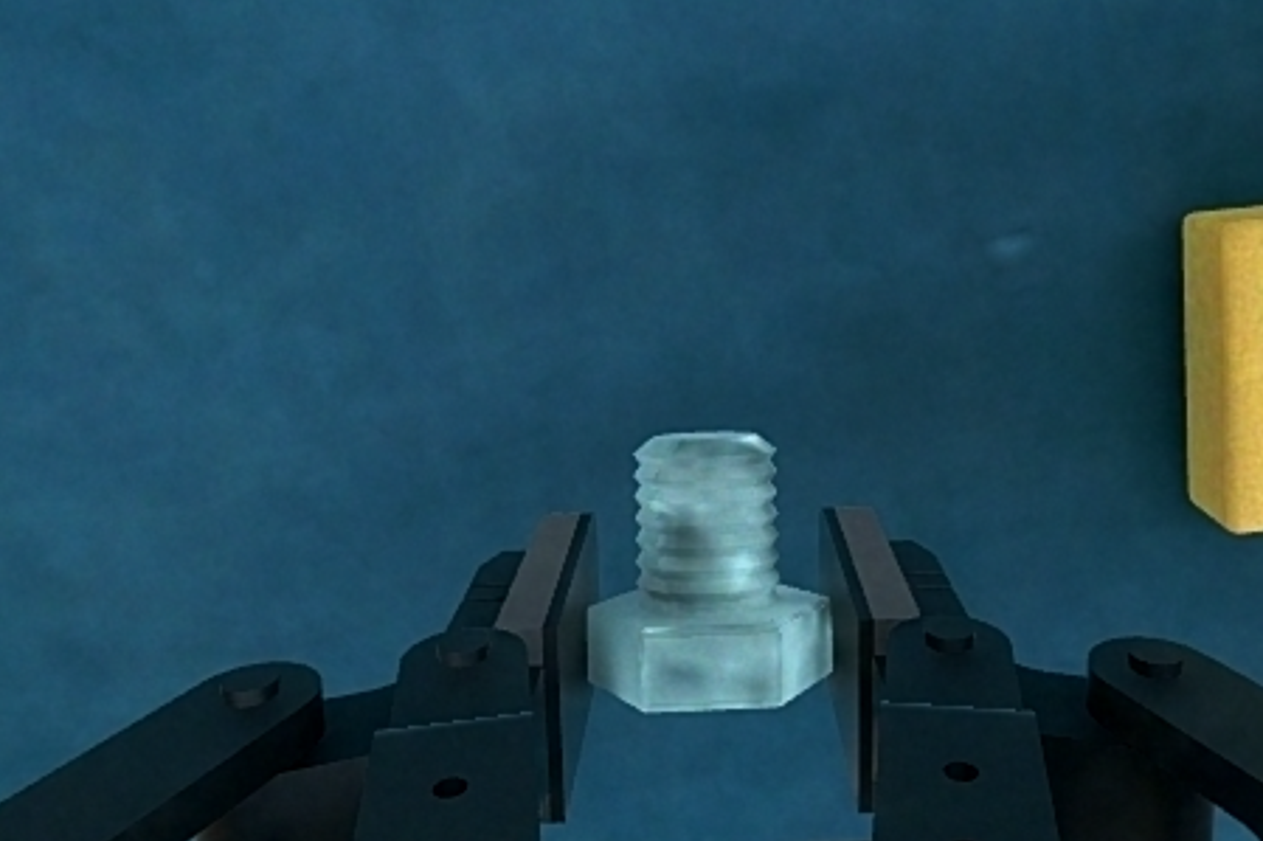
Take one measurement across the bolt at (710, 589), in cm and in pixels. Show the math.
Physical size ≈ 3.2 cm
Edges: (710, 433), (710, 708)
Apparent size = 708 - 433 = 275 px
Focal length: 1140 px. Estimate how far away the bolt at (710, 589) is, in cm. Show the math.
Depth = focal length · physical size / apparent size = 1140 · 3.2 / 275 = 13.3 cm
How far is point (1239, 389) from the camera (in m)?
0.233
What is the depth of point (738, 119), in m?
0.236
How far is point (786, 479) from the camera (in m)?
0.250
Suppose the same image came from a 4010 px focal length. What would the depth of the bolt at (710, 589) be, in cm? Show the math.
Depth = focal length · physical size / apparent size = 4010 · 3.2 / 275 = 46.7 cm
